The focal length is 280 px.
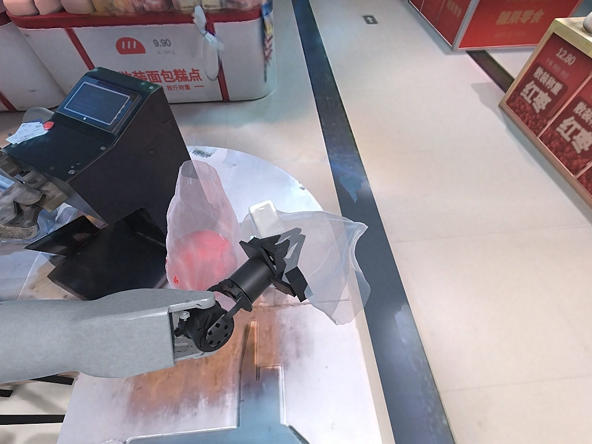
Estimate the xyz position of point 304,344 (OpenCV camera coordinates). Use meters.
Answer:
(0.021, 0.283, 0.641)

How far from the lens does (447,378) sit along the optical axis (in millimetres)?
1300

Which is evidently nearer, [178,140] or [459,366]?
[178,140]

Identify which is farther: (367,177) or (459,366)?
(367,177)

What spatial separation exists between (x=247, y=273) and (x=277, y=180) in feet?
1.791

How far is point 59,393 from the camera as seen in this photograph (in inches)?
49.88

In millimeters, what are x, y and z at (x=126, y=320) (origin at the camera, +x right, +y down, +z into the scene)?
(-216, 126, 355)

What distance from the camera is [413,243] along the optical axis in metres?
1.717

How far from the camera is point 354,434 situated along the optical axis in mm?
547

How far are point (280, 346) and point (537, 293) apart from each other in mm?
1638

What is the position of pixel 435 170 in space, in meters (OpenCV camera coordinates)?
(1.037, -0.386, 2.074)

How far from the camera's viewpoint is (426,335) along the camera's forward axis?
4.629ft

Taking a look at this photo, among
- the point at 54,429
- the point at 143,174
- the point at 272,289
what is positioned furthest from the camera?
the point at 54,429

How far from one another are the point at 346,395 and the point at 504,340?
1267 millimetres

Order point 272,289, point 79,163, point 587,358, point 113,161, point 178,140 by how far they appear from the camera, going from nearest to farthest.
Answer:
1. point 79,163
2. point 113,161
3. point 178,140
4. point 272,289
5. point 587,358

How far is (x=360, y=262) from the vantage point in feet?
5.382

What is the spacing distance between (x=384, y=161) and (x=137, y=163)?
1.919 m

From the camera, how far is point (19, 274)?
0.740 meters

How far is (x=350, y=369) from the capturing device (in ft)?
2.009

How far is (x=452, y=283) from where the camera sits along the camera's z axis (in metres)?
1.567

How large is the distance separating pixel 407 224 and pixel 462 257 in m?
0.365

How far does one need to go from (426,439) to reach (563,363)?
792 mm

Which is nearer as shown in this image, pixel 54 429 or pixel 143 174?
pixel 143 174
